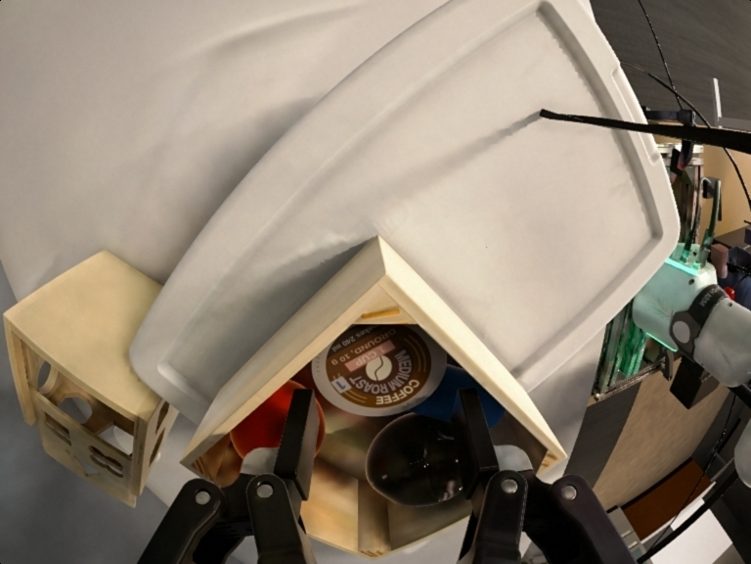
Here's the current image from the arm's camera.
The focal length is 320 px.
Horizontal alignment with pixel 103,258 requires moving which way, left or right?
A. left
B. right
A.
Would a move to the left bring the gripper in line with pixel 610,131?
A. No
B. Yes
A.
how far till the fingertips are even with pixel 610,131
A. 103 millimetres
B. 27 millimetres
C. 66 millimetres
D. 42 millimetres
C.
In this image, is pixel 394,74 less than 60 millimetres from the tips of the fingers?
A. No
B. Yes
A.
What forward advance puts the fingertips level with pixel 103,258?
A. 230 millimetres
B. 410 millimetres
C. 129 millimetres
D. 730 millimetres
C.
